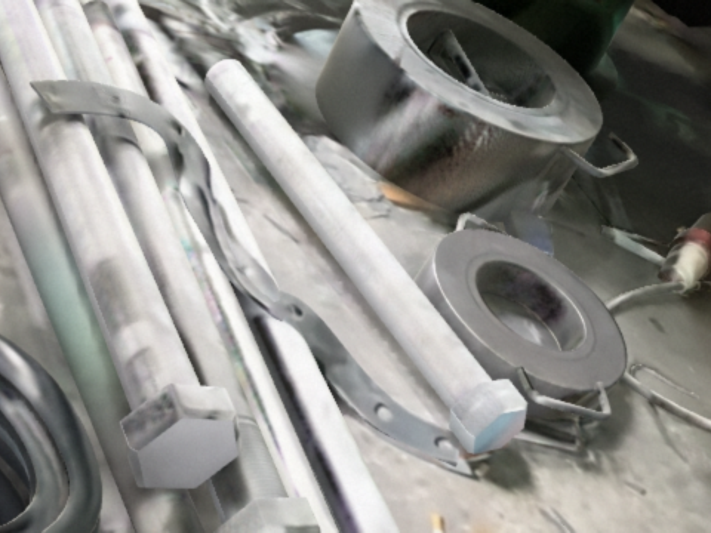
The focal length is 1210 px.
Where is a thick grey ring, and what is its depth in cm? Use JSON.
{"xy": [459, 150], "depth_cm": 163.6}
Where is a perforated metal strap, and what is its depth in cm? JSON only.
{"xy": [190, 162], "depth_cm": 136.3}
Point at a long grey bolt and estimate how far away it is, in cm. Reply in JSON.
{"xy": [171, 452], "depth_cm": 98.9}
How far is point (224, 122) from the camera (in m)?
1.601
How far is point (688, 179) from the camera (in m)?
2.151
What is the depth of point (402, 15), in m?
1.760
